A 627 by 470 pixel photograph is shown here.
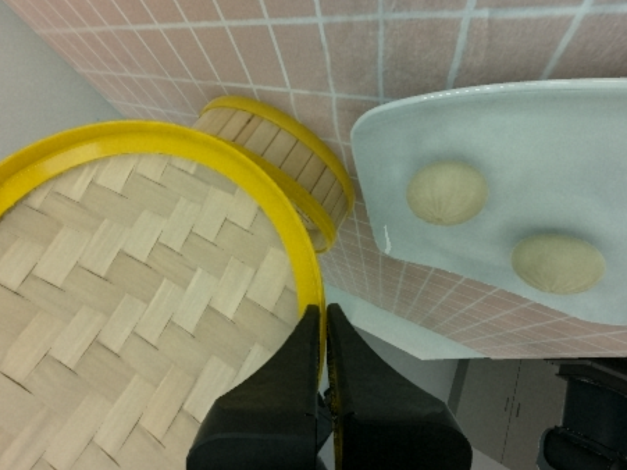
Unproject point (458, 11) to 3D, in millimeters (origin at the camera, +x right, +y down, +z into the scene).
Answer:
(67, -104, 114)

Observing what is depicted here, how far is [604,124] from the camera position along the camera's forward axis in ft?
0.39

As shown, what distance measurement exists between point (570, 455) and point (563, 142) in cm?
54.3

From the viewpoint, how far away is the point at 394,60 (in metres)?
0.14

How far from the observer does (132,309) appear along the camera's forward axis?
145mm

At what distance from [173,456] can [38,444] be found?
70mm

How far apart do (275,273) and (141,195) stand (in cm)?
9.9

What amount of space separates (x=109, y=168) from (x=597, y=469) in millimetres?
694

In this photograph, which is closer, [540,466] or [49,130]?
[49,130]

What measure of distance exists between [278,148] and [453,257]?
0.778 feet

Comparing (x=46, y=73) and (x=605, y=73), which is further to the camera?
(x=46, y=73)

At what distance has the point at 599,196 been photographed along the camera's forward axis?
0.499 feet

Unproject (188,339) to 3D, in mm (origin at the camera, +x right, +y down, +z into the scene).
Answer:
(-71, 59, 139)

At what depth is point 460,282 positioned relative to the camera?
0.37m

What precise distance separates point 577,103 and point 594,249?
4.66 inches

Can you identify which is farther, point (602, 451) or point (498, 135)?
point (602, 451)

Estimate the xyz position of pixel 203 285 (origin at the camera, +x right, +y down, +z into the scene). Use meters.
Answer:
(-0.065, 0.030, 0.144)

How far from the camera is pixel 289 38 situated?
0.16 m

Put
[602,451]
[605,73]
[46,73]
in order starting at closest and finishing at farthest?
[605,73], [46,73], [602,451]

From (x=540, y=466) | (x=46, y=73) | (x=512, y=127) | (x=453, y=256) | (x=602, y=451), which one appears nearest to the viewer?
(x=512, y=127)

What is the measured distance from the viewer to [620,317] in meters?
0.22

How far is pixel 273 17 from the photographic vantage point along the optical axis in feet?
0.51

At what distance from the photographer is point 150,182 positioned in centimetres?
15.0
